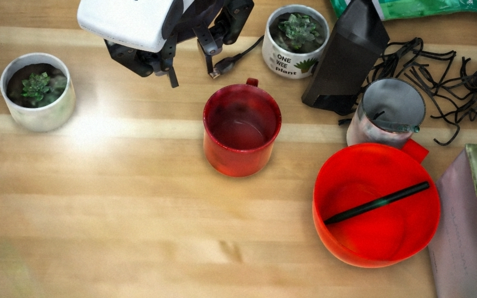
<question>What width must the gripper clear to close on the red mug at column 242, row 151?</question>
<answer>roughly 3.4 in</answer>
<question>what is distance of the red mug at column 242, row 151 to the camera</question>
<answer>Approximately 28.9 in.</answer>
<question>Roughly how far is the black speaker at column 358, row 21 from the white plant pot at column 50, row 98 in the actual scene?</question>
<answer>approx 14.5 in</answer>
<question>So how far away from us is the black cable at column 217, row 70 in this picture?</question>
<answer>Maybe 34.1 in.</answer>
